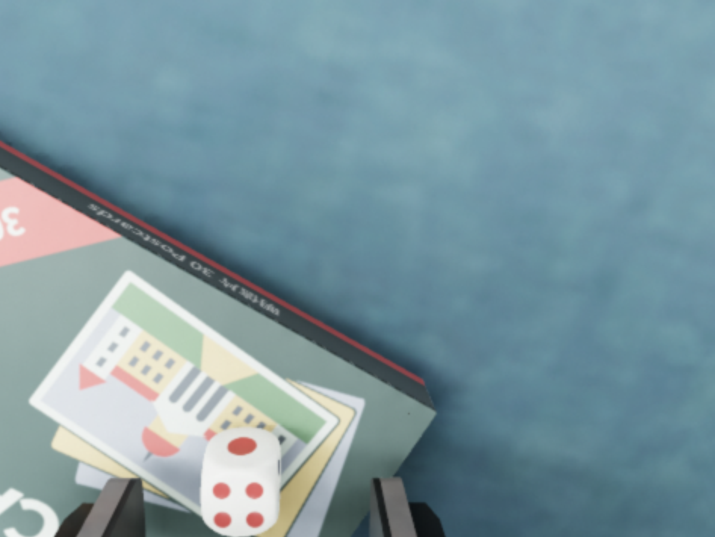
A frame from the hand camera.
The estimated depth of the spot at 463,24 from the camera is fourteen centimetres.
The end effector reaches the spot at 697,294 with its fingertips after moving twelve centimetres right, five centimetres up and three centimetres forward.
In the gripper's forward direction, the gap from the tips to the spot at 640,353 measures three centimetres.
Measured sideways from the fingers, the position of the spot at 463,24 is five centimetres right.
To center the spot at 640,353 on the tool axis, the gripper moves ten centimetres right and three centimetres up.
